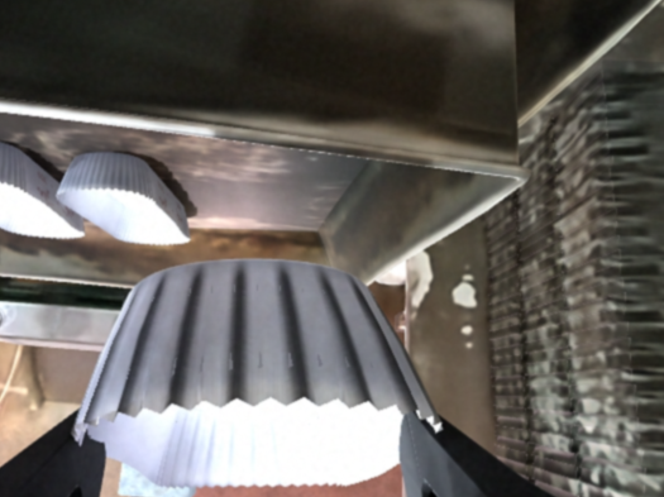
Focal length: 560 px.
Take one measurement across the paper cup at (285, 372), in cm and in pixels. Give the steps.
True span ≈ 5.2 cm
Edge pixels: (91, 376), (415, 370)
Span in the image = √((415 - 91)² + (376 - 370)²) = 324 px
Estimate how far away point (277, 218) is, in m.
0.482
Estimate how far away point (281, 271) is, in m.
0.094
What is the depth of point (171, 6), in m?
0.179
